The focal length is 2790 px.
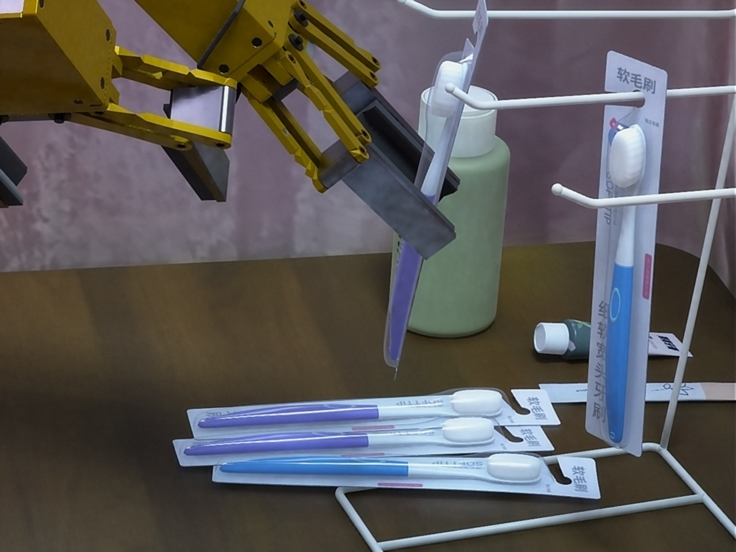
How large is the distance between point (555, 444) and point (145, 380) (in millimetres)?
259

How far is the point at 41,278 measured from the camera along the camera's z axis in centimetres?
185.7

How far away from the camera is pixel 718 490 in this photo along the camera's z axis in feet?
5.39

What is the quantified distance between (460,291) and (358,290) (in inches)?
3.97

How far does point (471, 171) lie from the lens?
5.748 ft

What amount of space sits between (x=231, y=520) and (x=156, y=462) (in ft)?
0.26

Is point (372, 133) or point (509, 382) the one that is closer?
point (372, 133)

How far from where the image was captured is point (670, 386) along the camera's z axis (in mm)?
1747

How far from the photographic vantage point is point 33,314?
1807mm

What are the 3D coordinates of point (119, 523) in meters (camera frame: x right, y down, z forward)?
(-0.140, 0.140, 1.573)

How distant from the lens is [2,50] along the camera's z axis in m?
1.16

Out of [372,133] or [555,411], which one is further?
[555,411]

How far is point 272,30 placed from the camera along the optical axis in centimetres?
140.9

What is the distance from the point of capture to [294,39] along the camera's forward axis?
143.2cm

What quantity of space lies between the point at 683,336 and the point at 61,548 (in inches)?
19.01

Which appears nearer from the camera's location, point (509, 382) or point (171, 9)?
point (171, 9)

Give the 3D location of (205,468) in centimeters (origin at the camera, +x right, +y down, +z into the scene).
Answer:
(-9.5, 11.3, 163.5)

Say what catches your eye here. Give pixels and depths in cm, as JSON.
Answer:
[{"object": "white wire rack", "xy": [716, 512], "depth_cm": 161.0}, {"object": "blue toothbrush packet", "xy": [620, 236], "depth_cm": 145.6}, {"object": "purple toothbrush packet", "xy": [430, 168], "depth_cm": 146.9}]
